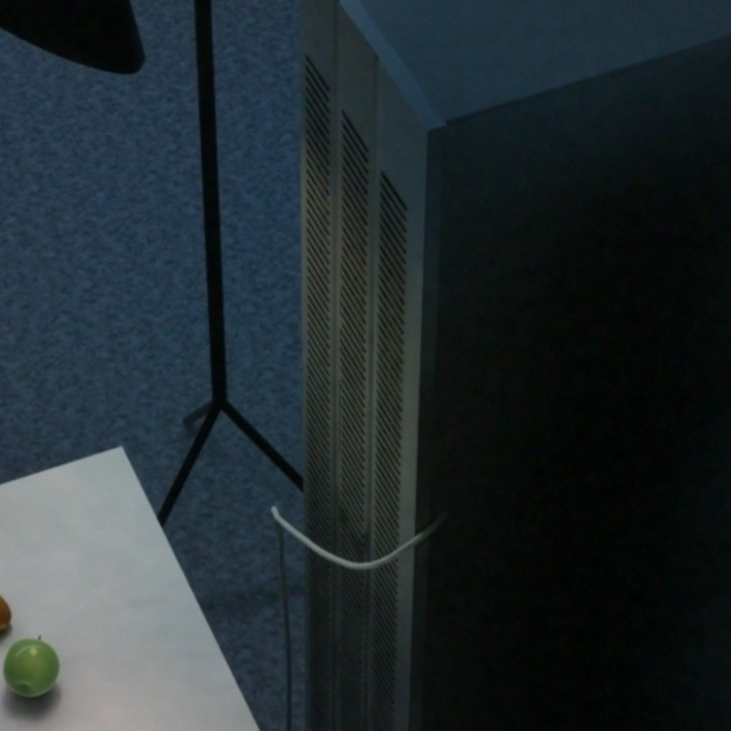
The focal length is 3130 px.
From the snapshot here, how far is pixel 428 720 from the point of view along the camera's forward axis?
177.93 inches

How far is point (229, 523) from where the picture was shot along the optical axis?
5520mm

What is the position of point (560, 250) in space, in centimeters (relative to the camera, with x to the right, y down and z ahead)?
(24.4, -14.4, 390.7)

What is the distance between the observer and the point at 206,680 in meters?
4.34

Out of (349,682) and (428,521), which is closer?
(428,521)

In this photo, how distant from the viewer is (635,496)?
14.274 ft

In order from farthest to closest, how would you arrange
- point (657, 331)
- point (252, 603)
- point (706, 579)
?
point (252, 603), point (706, 579), point (657, 331)

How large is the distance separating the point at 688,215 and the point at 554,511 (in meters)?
0.53

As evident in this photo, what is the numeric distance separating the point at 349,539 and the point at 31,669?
0.53 metres

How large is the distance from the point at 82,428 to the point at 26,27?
6.344 ft

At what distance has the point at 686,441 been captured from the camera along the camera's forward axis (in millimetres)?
4311

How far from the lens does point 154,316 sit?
5.87 metres

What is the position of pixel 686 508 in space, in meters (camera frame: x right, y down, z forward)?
(0.455, 0.203, 4.426)

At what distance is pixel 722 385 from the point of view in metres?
4.25

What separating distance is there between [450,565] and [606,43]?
856 millimetres

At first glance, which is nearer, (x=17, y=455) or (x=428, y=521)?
(x=428, y=521)

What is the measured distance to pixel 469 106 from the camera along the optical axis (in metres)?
3.68
